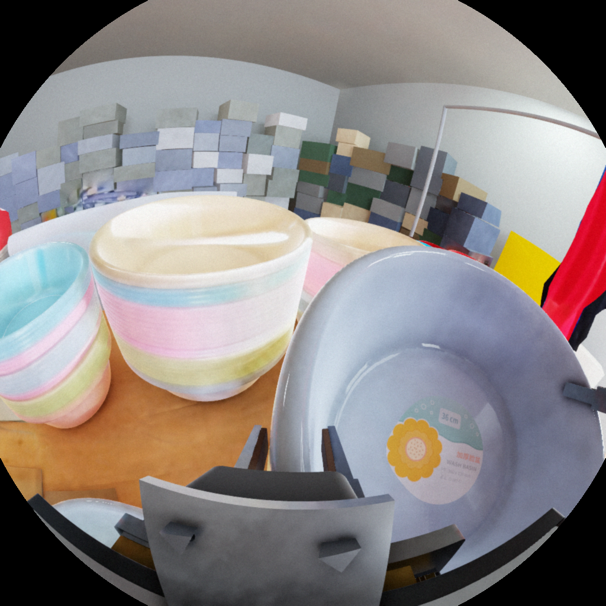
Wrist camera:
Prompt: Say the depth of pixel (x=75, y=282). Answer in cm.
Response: Around 25.3 centimetres.

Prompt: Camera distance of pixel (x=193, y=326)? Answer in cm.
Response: Around 26.7 centimetres.

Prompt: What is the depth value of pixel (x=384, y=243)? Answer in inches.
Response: Around 28.7 inches.

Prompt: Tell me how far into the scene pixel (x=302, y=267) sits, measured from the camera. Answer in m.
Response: Around 0.358 metres.

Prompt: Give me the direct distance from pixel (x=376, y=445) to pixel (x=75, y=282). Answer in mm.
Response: Around 478 millimetres.

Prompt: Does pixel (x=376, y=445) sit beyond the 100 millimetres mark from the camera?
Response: Yep.

